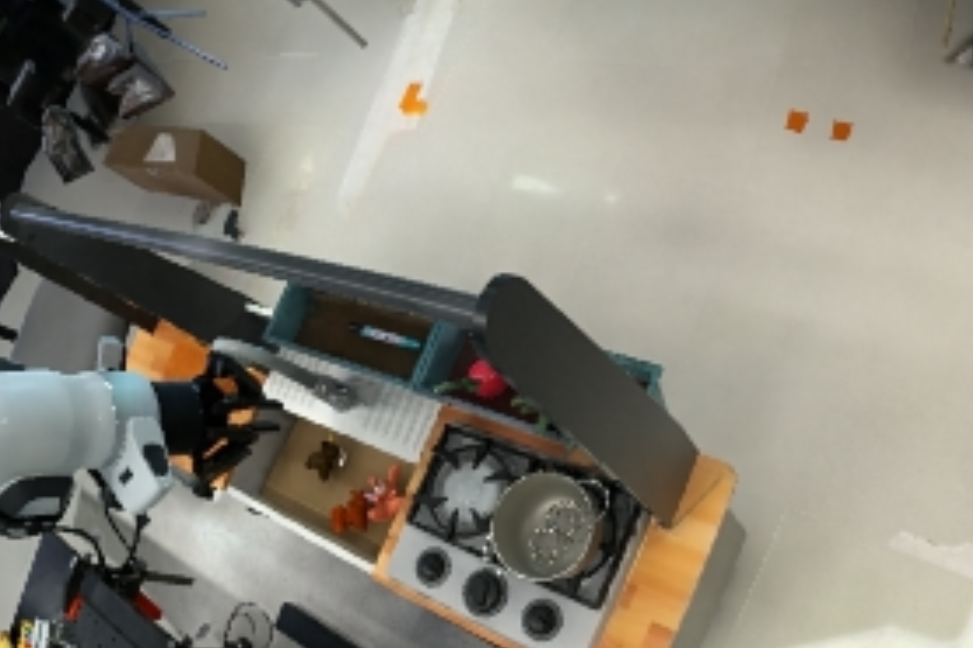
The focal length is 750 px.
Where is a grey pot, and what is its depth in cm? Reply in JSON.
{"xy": [512, 513], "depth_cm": 83.3}
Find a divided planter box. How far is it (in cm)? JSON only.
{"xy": [432, 366], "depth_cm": 82.4}
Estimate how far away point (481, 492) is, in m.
0.905
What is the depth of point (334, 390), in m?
0.990
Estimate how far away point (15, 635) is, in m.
1.168
